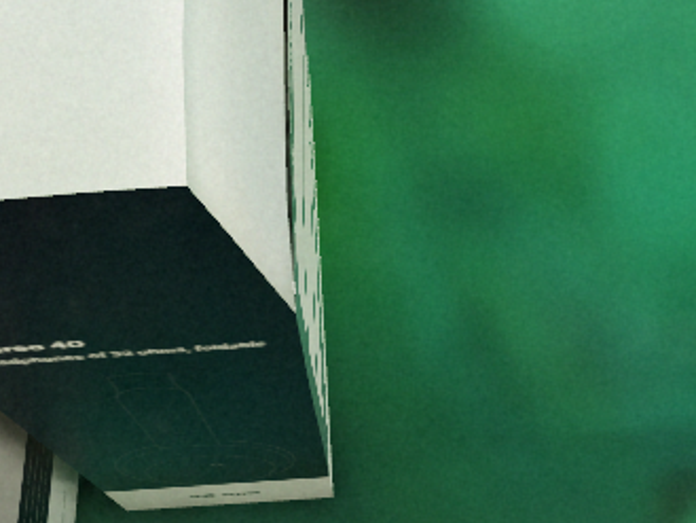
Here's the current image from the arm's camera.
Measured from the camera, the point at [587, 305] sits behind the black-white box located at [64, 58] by 30.3 centimetres.
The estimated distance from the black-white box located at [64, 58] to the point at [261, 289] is 6.9 centimetres.
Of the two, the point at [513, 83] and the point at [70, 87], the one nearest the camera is the point at [70, 87].
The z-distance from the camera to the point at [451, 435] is 47.5 centimetres.
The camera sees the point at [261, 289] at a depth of 23.4 centimetres.
